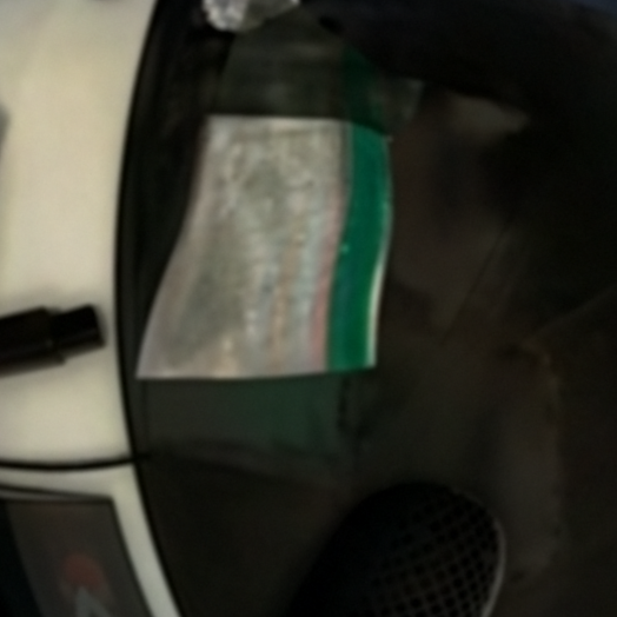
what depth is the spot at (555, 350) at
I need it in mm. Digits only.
169

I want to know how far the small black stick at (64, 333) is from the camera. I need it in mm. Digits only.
141

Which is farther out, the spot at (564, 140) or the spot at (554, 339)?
spot at (564, 140)

